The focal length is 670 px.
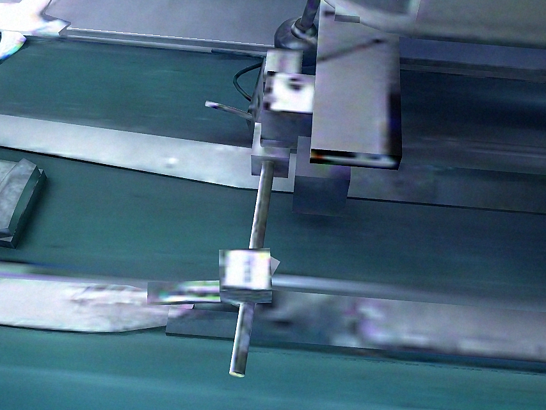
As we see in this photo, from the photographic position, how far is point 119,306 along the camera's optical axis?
0.276m

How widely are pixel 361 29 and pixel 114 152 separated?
0.140 metres

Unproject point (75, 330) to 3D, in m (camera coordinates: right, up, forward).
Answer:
(-0.079, -0.051, 0.270)

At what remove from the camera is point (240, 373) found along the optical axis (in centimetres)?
21.4

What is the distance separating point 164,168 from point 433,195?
12.6 centimetres

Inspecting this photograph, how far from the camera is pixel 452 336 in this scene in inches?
10.27

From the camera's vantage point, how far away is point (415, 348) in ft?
0.846

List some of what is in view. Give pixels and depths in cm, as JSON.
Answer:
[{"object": "metal clamp", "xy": [244, 290], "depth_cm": 21.9}, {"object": "long flat metal strip", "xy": [132, 148], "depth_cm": 32.1}, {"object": "rail", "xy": [431, 325], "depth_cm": 26.3}]

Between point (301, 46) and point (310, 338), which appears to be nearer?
point (310, 338)

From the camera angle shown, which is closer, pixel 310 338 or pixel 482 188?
pixel 310 338

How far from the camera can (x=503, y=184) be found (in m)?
0.314

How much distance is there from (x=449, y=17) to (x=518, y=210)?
0.386ft

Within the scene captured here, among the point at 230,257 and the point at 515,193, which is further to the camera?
the point at 515,193

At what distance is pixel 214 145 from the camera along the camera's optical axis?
0.323 meters

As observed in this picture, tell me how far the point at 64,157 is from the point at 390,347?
174 millimetres

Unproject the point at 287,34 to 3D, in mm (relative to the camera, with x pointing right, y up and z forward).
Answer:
(7, 87, 343)

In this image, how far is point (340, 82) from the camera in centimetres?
22.3

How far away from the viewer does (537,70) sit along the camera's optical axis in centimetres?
35.1
